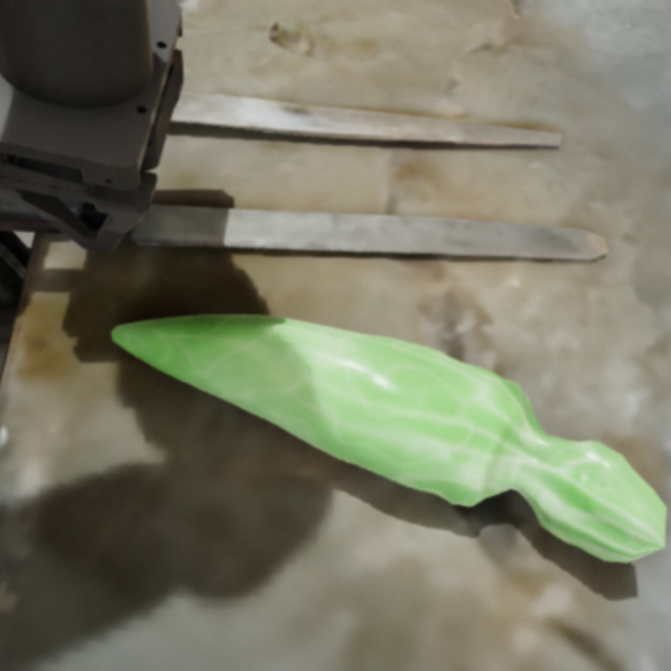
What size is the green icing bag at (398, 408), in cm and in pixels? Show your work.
Real span ≈ 21.9 cm
Endpoints: (164, 318), (665, 512)
Apparent span = √((665 - 164)² + (512 - 318)²) = 537 px
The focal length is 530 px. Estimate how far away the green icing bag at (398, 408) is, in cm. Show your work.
Distance = focal length · real span / apparent span = 530 · 21.9 / 537 = 21.6 cm
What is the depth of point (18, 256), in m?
0.904
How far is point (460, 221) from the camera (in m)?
0.309
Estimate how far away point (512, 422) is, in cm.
21.2
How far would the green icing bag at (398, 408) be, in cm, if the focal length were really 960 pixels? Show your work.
Distance = focal length · real span / apparent span = 960 · 21.9 / 537 = 39.2 cm
